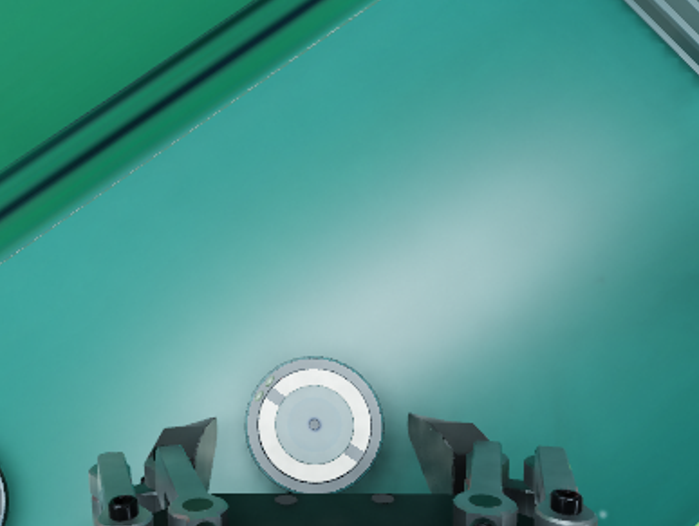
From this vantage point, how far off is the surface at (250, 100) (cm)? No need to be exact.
28 centimetres
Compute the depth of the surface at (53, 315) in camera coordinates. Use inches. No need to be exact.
10 inches
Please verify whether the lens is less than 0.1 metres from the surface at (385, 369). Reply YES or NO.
NO
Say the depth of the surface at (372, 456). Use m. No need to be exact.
0.24 metres
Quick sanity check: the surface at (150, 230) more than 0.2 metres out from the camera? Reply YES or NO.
YES
